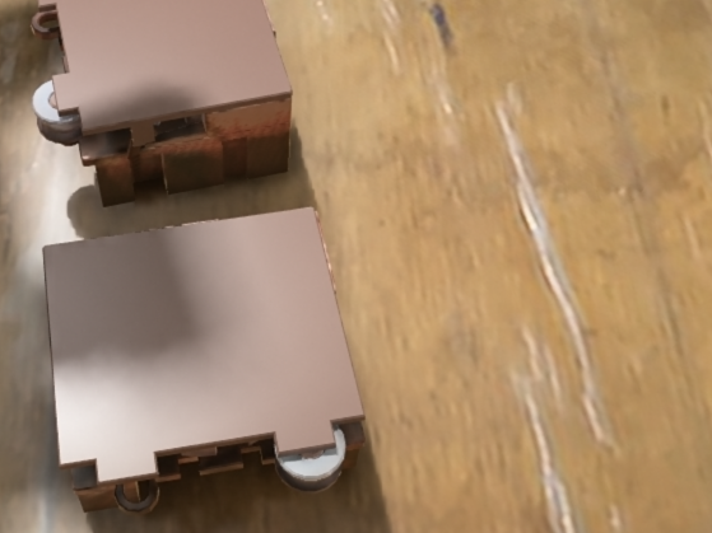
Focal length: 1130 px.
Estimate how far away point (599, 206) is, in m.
0.276
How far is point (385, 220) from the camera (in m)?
0.273
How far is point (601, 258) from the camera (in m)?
0.267
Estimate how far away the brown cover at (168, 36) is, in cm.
26.3
